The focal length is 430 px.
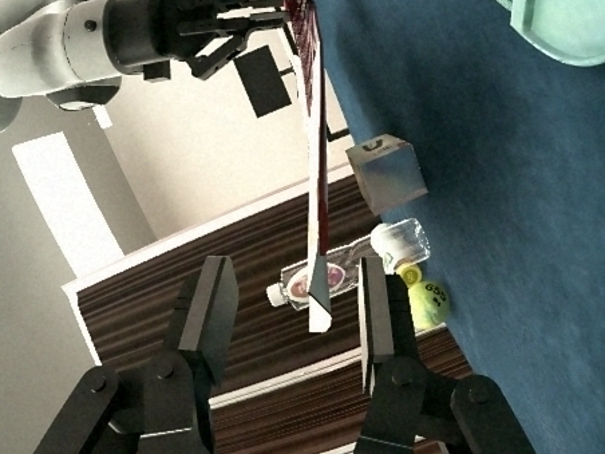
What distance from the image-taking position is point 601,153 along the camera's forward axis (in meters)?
0.120

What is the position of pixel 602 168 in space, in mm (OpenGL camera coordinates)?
(104, 21, -122)

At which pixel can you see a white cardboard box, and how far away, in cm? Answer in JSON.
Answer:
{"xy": [378, 161], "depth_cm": 42.4}

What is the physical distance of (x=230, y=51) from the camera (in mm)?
379

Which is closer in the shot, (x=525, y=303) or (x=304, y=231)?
(x=525, y=303)

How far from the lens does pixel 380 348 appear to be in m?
0.102

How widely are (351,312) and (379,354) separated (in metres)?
1.095

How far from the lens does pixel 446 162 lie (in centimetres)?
32.5

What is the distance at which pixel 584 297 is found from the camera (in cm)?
16.7

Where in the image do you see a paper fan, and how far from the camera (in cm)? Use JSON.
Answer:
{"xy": [313, 289], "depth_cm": 21.4}

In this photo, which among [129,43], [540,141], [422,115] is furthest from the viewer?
[129,43]

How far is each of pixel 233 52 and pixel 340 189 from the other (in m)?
0.795

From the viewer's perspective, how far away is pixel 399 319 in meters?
0.114

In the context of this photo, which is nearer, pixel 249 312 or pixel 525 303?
pixel 525 303

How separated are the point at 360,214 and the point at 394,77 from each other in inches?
31.23

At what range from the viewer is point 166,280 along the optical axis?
4.019 ft

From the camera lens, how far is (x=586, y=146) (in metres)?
0.128

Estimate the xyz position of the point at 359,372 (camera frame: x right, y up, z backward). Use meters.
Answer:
(0.143, -0.375, -1.049)

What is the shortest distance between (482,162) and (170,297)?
1.130 metres
